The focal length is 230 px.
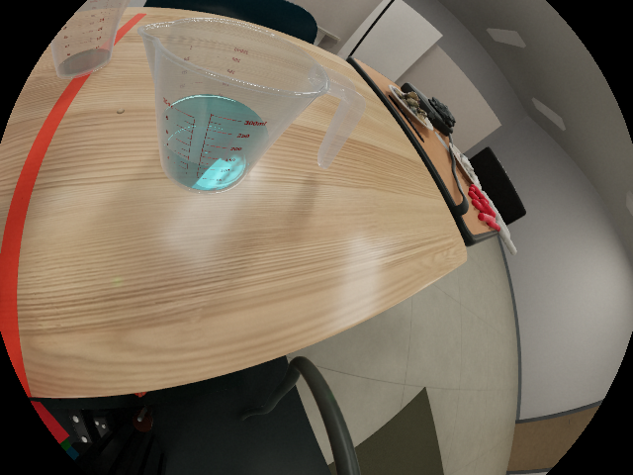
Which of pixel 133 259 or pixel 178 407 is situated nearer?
pixel 133 259

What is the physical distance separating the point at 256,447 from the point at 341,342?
0.81m

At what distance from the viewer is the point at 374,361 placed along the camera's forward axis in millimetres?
1028

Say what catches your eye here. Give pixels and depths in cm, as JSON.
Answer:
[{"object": "blue liquid container", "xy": [218, 115], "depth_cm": 7.5}]

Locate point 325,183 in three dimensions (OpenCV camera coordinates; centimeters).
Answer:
(0.8, -4.8, 20.0)

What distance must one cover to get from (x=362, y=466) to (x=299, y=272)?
49.53 inches

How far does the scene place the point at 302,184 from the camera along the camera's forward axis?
0.18 metres

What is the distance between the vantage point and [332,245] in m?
0.17

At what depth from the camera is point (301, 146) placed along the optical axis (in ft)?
0.67

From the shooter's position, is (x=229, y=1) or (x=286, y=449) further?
(x=229, y=1)

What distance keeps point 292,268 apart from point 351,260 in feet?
0.17

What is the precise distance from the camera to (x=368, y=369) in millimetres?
988

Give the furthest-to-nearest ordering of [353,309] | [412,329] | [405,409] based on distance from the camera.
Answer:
[412,329] > [405,409] > [353,309]

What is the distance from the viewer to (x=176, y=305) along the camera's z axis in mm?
97

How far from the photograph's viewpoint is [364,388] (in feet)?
3.04

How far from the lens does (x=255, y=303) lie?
0.401 ft

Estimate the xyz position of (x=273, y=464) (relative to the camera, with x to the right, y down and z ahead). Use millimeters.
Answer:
(-64, 339, 213)

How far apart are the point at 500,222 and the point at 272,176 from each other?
0.74m
